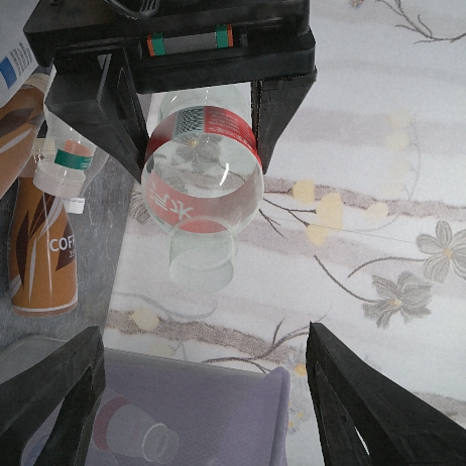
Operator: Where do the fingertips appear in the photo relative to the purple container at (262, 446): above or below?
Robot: In the photo, the fingertips are above the purple container at (262, 446).
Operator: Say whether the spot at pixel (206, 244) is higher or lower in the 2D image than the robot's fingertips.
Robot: In the 2D image, the spot at pixel (206, 244) appears higher than the robot's fingertips.
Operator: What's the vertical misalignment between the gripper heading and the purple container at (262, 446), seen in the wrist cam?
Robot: Looks like 21 cm down.
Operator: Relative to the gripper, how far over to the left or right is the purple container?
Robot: Close to 4 cm right.
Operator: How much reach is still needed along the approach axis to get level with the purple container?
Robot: Something like 11 cm.
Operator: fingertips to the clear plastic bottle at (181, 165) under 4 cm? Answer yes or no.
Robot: no
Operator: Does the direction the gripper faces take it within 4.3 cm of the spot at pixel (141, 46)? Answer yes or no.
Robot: no
